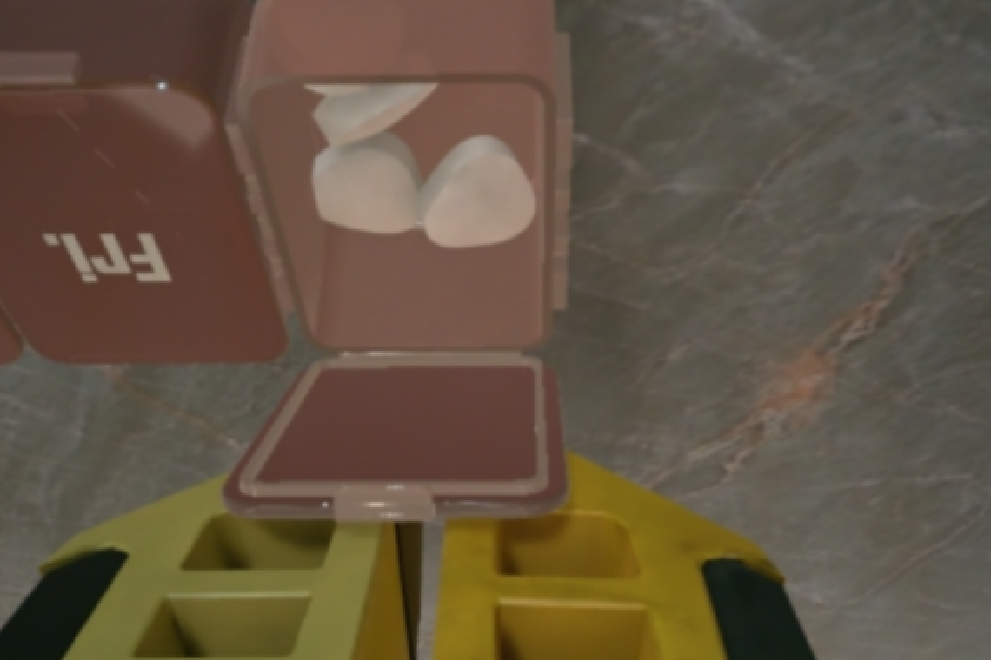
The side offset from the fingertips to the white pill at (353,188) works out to 1 cm left.
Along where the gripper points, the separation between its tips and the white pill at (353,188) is 2 cm.
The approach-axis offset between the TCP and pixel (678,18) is 3 cm.
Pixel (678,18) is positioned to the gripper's right.
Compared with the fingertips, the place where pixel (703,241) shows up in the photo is higher.
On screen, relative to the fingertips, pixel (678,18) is higher.
